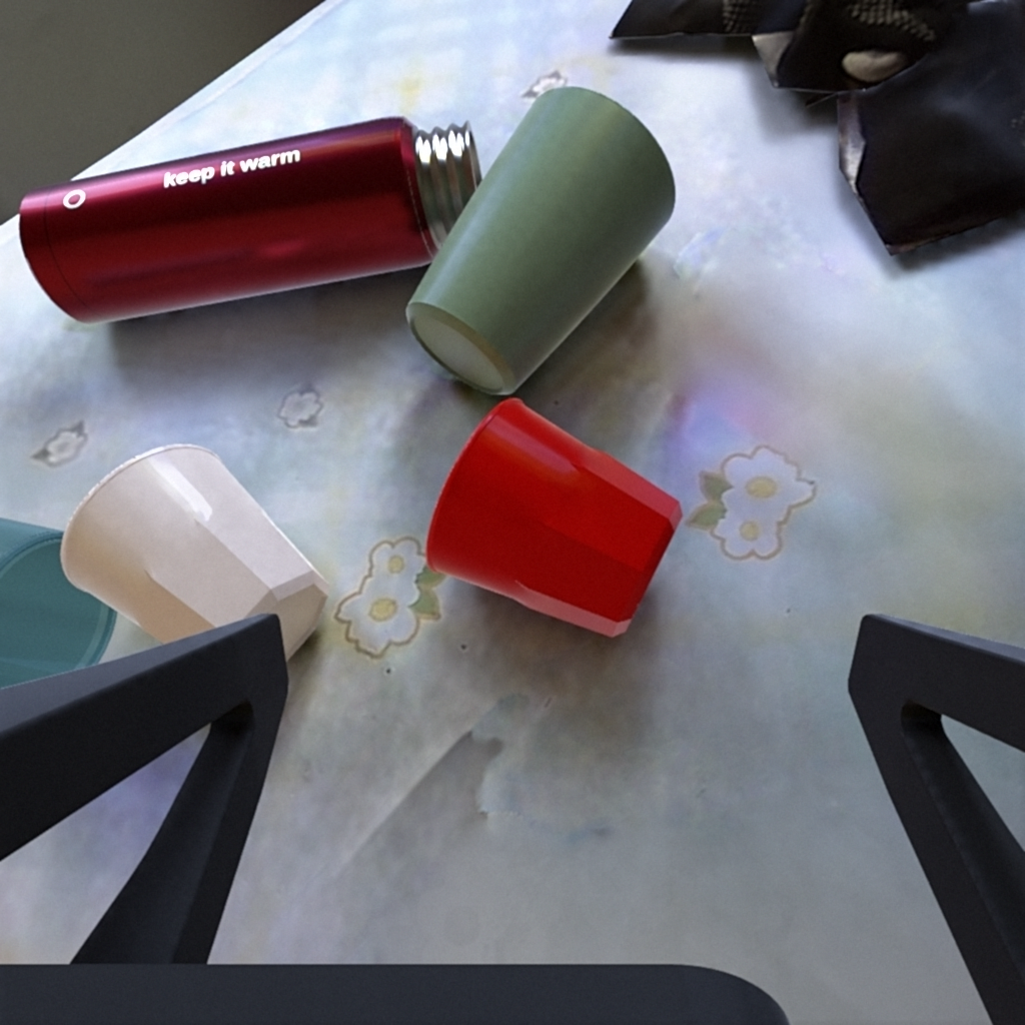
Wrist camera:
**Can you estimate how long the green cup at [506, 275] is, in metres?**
0.118 metres

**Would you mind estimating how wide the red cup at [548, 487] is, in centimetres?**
6.7 centimetres

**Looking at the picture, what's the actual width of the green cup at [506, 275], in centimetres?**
6.3 centimetres

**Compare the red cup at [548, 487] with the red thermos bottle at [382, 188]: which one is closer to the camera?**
the red cup

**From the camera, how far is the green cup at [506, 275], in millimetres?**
251 millimetres

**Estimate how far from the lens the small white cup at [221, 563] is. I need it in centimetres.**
22.1 centimetres

